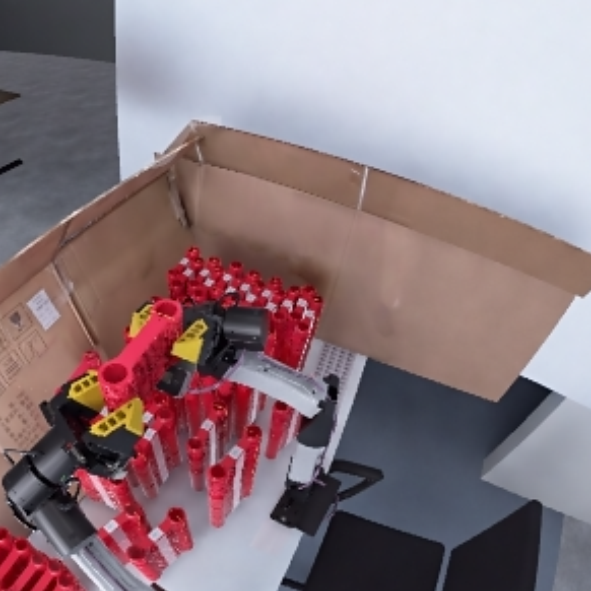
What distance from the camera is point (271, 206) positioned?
4.041 ft

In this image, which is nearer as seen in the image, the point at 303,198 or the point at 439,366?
the point at 303,198

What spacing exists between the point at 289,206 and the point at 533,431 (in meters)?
1.458

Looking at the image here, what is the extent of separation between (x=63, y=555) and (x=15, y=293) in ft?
2.054

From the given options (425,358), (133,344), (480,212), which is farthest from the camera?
(425,358)

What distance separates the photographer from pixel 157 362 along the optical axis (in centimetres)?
50.0

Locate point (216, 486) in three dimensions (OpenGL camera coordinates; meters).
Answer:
(-0.138, -0.360, -0.743)

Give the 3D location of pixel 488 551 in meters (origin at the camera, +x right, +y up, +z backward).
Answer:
(0.599, -0.747, -1.040)

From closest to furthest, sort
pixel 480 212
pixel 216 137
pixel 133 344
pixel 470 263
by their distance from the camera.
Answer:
pixel 133 344, pixel 480 212, pixel 216 137, pixel 470 263

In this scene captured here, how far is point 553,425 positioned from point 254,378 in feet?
5.085

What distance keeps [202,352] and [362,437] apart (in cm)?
171.7

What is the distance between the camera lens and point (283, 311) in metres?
1.082

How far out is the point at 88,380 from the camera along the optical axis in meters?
0.444

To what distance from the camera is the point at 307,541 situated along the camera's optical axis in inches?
64.12

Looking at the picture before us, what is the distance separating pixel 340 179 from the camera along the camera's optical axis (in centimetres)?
104.6

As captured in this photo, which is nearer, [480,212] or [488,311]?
[480,212]

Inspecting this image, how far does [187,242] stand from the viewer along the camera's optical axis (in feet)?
4.399

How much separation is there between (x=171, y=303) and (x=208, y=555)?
0.732m

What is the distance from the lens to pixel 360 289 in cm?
131.6

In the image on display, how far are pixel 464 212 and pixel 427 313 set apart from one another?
41.9 cm

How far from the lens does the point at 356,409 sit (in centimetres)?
218.6

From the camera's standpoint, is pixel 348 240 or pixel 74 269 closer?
pixel 74 269

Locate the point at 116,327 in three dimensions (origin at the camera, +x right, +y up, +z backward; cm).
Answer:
(-48.4, -9.2, -109.6)
